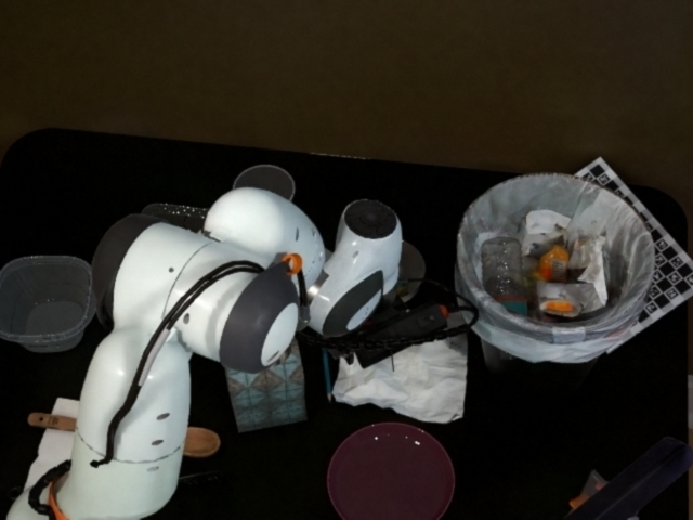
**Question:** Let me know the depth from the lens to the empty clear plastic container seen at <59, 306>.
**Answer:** 210 cm

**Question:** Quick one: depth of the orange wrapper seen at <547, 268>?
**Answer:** 186 cm

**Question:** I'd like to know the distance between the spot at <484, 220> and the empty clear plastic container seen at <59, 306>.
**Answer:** 73 cm

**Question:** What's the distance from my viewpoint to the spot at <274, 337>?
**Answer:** 124 cm

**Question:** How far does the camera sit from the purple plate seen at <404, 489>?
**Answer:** 189 cm

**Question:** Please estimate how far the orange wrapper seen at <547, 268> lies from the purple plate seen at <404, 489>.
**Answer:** 39 cm

